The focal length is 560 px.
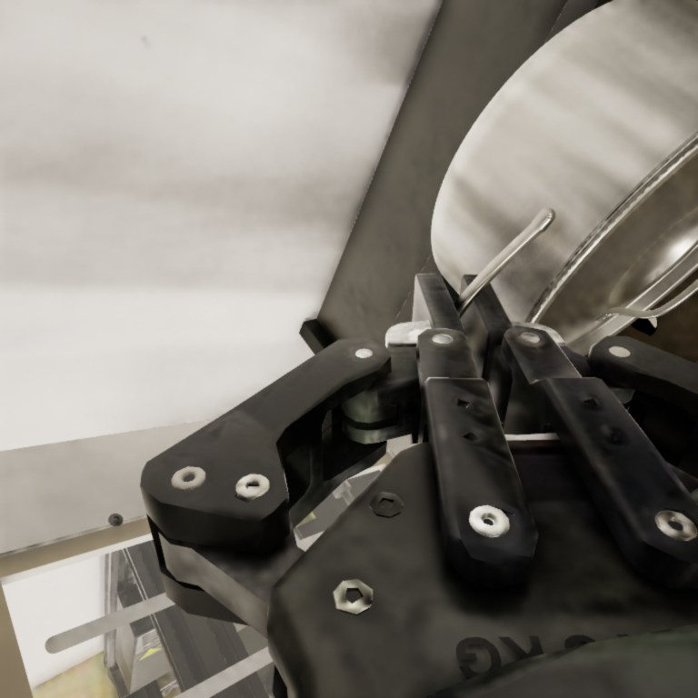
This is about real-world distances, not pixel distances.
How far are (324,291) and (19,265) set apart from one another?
19.3cm

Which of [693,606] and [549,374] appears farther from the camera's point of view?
[549,374]

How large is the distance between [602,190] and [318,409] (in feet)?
0.291

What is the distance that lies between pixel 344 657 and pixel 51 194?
0.741 ft

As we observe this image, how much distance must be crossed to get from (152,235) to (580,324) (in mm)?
198

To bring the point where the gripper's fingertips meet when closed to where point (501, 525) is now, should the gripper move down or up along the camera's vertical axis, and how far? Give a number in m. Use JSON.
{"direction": "down", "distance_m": 0.037}

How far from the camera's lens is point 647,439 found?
0.089 metres

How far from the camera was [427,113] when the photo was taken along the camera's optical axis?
28.7 cm

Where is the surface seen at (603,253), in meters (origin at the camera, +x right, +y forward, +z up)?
(0.069, 0.153, 0.026)

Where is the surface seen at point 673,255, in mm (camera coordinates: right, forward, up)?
(112, 193, 32)

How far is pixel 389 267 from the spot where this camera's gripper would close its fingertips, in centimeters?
16.8

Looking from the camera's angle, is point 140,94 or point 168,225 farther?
point 168,225

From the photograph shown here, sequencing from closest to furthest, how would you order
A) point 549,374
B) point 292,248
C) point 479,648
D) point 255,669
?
point 479,648
point 549,374
point 255,669
point 292,248

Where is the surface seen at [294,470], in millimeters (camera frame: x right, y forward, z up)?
(-11, 113, -25)

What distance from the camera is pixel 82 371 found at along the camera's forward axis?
12.32 inches

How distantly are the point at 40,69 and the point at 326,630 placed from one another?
20.9 cm

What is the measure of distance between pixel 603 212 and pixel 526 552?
0.314ft

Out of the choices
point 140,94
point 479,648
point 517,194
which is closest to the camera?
point 479,648

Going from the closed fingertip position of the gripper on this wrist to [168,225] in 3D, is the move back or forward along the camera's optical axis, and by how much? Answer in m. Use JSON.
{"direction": "forward", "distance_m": 0.103}

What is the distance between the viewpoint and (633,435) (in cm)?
9.0

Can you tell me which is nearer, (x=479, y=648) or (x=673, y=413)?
(x=479, y=648)

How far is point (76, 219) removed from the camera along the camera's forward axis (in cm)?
24.3

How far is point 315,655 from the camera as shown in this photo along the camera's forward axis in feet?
0.215

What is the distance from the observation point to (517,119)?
150 millimetres

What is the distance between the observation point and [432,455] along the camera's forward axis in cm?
9.2

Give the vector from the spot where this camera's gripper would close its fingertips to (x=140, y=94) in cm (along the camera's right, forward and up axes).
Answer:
(-11.2, 4.9, 8.6)

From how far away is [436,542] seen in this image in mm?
80
